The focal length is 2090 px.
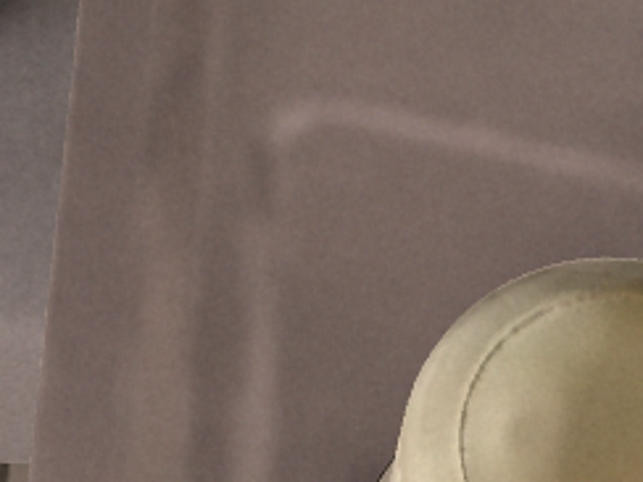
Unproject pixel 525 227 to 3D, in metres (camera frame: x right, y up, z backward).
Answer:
(0.042, 0.003, -0.433)

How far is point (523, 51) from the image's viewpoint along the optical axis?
17.62 inches

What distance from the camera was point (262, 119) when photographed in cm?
44.2

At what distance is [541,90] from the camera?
443 millimetres

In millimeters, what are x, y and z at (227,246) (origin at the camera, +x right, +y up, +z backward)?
(-19, -1, -429)

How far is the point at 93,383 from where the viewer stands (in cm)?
40.9

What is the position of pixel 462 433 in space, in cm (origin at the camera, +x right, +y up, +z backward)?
(2.2, -3.0, -32.4)

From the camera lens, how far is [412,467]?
0.325 metres

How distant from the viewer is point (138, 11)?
1.459ft

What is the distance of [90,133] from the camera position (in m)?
0.432

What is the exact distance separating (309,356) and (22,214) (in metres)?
0.716

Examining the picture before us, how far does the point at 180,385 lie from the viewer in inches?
16.37

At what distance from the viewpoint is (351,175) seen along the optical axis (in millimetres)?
439

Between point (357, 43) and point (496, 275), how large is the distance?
0.061 metres
